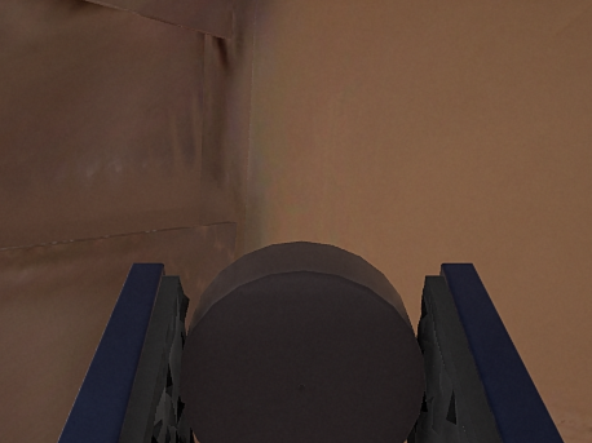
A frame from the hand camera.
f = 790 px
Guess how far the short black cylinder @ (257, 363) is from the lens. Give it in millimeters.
87 mm
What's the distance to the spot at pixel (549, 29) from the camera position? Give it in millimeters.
350 mm
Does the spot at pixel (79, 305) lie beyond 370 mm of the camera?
no
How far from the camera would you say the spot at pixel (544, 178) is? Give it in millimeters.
355 mm
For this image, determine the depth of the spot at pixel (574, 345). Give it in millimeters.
358 mm
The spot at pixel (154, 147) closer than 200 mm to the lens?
no
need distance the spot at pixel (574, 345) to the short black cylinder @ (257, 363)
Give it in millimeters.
304 mm
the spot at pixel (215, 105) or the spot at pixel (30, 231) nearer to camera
the spot at pixel (30, 231)
